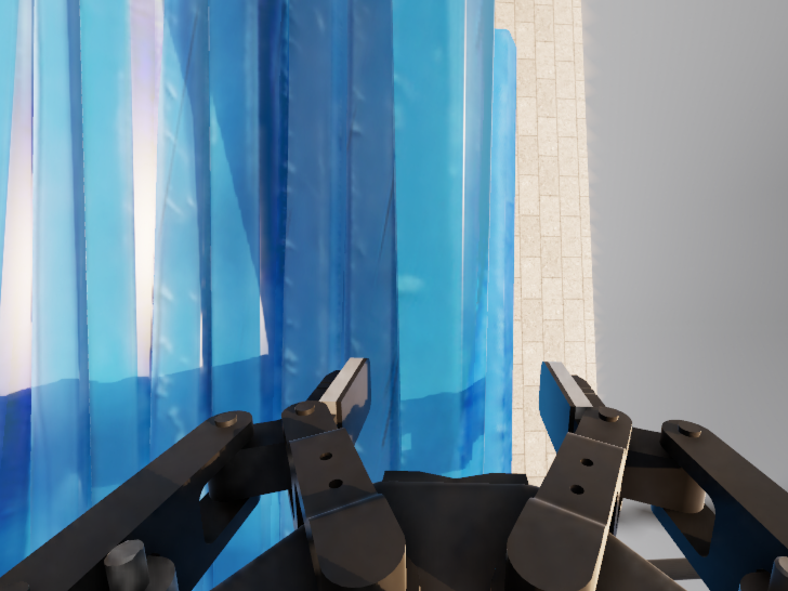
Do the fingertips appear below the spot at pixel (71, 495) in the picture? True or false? false
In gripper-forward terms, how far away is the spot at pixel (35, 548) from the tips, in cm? about 1.5 centimetres
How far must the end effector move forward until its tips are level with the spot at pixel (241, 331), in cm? about 2.8 centimetres
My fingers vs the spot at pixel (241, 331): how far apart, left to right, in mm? left 97 millimetres
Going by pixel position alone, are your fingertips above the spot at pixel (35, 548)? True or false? true
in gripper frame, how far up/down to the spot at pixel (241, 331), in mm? up 11 millimetres
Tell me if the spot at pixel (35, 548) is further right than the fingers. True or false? false
